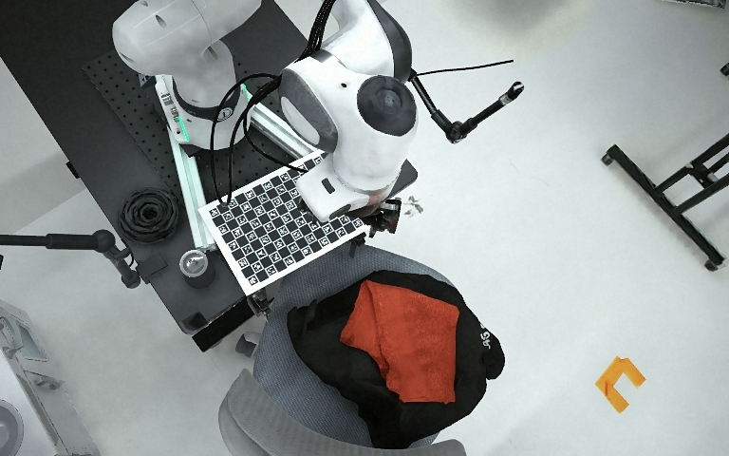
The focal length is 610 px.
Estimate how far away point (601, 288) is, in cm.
215.9
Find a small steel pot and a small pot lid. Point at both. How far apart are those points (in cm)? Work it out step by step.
Small steel pot: pixel (205, 280), depth ≈ 119.4 cm
Small pot lid: pixel (197, 263), depth ≈ 116.4 cm
Gap in the image plane ≈ 3.6 cm
Depth gap = 119.4 − 116.4 = 3.0 cm
Straight-line distance = √(gap in the image plane² + depth gap²) = √(3.6² + 3.0²) = 4.7 cm
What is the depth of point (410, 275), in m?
1.443
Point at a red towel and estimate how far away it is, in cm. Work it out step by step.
Position in the image: (421, 374)
Opposite edges: (341, 331), (455, 356)
Size in the image = √((455 − 341)² + (356 − 331)²) = 117 px
Actual size ≈ 25.6 cm
Depth = focal length × actual size / size in the image = 610 × 25.6 / 117 = 133.5 cm
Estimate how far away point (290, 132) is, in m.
1.307
